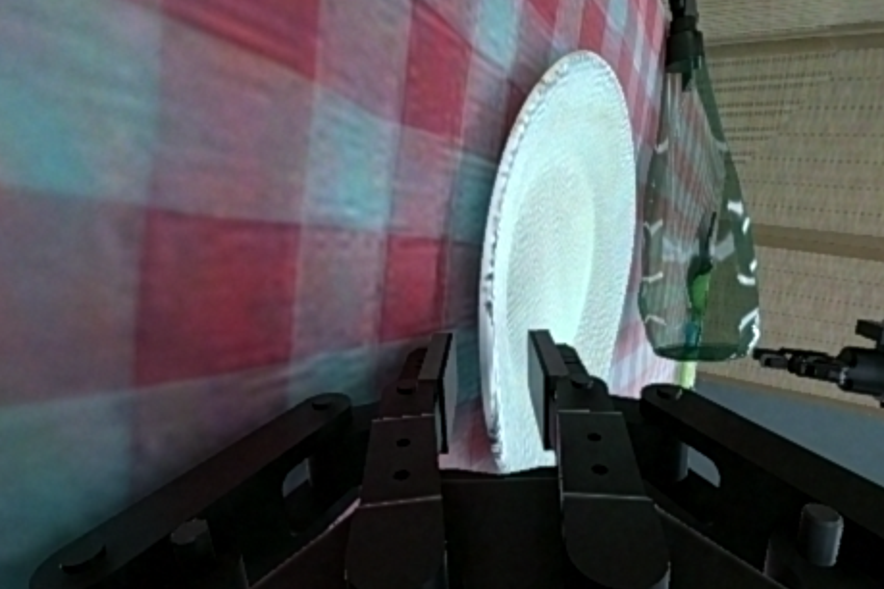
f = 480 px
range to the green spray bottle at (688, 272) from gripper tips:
27.0 cm
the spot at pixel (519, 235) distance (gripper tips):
7.0 cm
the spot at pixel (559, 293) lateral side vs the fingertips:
right
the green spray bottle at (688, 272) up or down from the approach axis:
down
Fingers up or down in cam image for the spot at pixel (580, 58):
up
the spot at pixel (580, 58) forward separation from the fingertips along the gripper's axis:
7.3 cm
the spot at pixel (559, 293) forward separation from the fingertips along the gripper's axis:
10.6 cm
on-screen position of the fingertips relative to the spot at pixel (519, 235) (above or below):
below
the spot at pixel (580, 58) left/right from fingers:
right 3.6 cm
